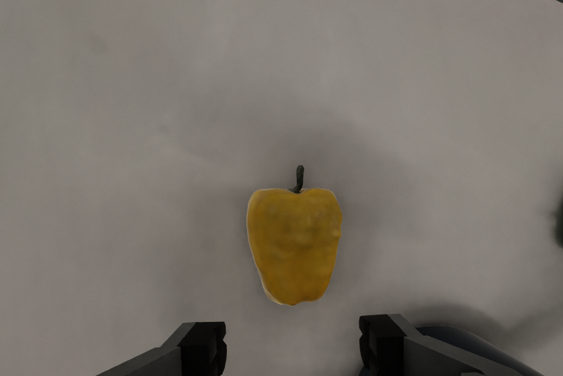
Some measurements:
The gap between the jaw tips and the yellow bell pepper at (303,246) is about 0.066 m.
Depth aside, aligning with the surface at (536,101) needs a move of 0.233 m to the right and 0.150 m up.
The axial distance from the jaws to the surface at (536,101) is 0.126 m.
Compared with the fingertips, the surface at (400,185) sits off to the side by 0.105 m to the right.
To be level with the surface at (400,185), the gripper must still advance 0.127 m.
